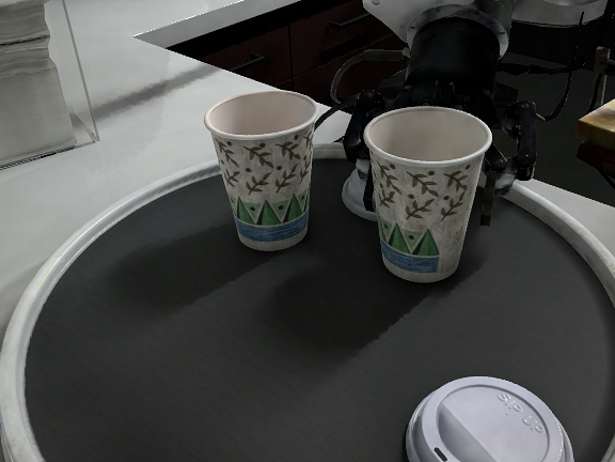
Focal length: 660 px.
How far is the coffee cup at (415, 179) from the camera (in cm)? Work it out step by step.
Physical size ≈ 13.1 cm
Endpoints: (390, 272), (436, 106)
Size in pixels = √((436 - 390)² + (272 - 106)²) = 172 px
Depth = focal length · physical size / size in pixels = 660 · 13.1 / 172 = 50.3 cm
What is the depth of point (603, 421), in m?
0.388
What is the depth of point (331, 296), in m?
0.496
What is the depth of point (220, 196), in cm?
62.5
